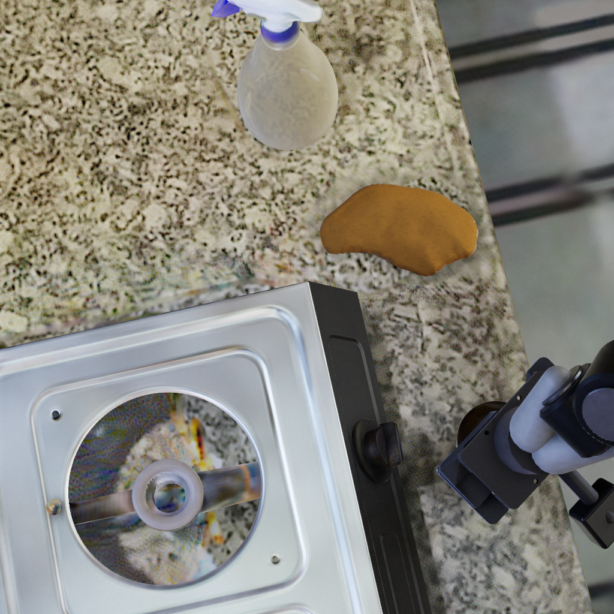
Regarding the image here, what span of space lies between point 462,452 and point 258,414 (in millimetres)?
171

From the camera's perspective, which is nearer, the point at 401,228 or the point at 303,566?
the point at 303,566

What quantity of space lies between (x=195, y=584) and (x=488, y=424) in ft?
0.89

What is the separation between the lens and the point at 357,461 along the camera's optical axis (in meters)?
1.30

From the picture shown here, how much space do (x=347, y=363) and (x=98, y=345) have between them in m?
0.21

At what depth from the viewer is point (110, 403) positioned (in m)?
1.32

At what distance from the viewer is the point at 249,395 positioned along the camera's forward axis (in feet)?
4.31

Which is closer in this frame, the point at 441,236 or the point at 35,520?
the point at 35,520

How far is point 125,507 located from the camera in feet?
4.33

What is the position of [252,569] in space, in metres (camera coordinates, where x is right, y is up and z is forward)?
(-0.044, -0.212, 1.274)

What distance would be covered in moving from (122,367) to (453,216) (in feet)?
1.14

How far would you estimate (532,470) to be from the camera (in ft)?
4.10

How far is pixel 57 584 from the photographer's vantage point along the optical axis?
1.28 meters

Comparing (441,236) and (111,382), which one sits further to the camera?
(441,236)

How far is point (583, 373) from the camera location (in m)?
1.19

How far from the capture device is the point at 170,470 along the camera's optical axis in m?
1.32

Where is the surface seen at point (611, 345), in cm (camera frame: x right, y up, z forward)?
(22.3, -2.8, 115.7)
